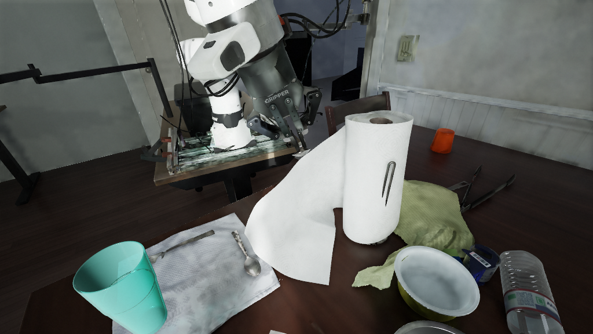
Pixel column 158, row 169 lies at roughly 87 cm from the camera.
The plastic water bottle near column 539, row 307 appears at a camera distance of 35 cm.
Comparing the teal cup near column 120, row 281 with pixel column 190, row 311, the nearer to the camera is the teal cup near column 120, row 281.
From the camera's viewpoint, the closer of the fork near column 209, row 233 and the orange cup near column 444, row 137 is the fork.
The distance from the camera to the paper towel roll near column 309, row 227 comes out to 56 cm.
